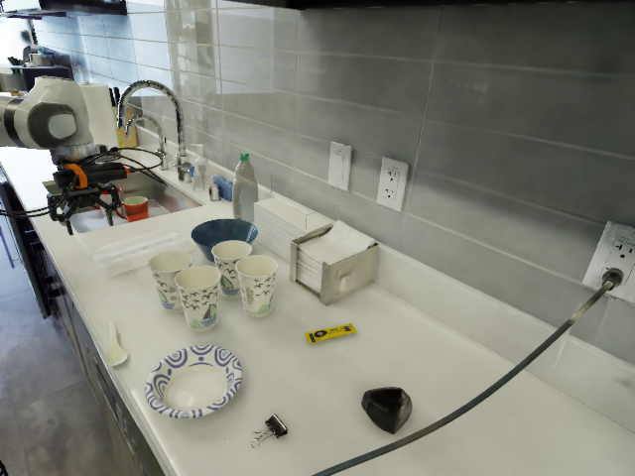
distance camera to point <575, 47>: 56cm.
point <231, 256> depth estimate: 90cm.
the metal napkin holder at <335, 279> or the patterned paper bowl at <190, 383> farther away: The metal napkin holder.
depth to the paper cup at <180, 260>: 84cm.
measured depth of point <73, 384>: 168cm.
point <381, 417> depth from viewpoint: 58cm.
